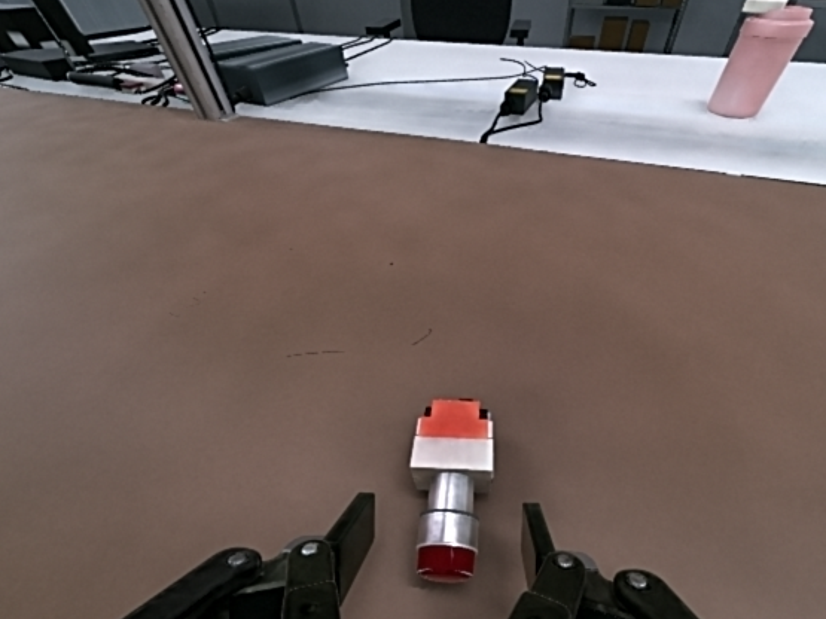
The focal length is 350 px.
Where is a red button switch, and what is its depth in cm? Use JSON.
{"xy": [466, 435], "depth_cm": 17.3}
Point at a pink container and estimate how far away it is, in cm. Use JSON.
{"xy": [743, 73], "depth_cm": 54.3}
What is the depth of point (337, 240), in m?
0.34
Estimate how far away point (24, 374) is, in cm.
23.9
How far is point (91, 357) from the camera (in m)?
0.25
